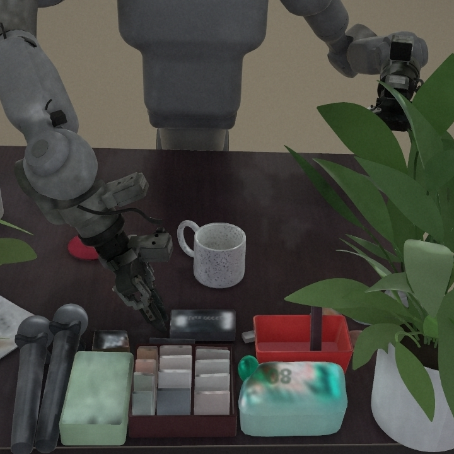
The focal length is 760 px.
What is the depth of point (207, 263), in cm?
131.0
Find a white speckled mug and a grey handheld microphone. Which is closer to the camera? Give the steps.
White speckled mug: pixel (212, 263), depth: about 130.6 cm
Grey handheld microphone: pixel (34, 334), depth: about 113.8 cm
Compare the depths: 113.8 < 130.6
Closer: grey handheld microphone
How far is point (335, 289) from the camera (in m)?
1.002
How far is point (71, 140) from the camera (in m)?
1.022
